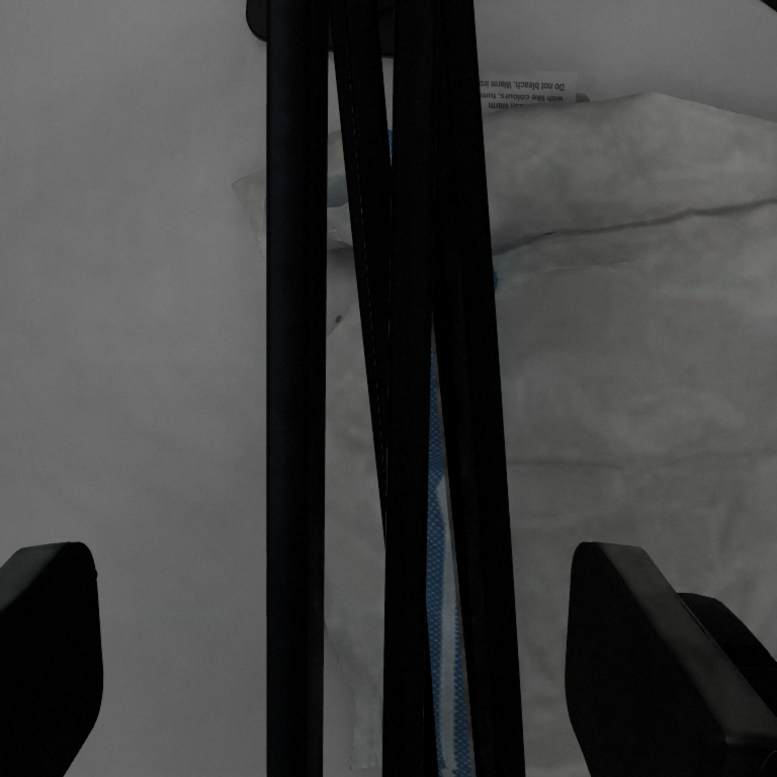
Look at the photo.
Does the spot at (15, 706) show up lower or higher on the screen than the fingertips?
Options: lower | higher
lower
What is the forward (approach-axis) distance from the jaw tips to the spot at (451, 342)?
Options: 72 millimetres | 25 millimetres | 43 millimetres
43 millimetres
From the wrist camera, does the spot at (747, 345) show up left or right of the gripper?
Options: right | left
right
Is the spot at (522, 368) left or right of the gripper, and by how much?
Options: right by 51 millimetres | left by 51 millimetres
right by 51 millimetres
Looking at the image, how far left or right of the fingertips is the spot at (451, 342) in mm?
right by 17 millimetres
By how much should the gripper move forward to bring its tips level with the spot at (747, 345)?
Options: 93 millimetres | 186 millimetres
186 millimetres
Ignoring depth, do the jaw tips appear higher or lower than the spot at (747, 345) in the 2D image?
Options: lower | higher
lower
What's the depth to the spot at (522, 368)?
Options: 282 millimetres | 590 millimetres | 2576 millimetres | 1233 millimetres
282 millimetres
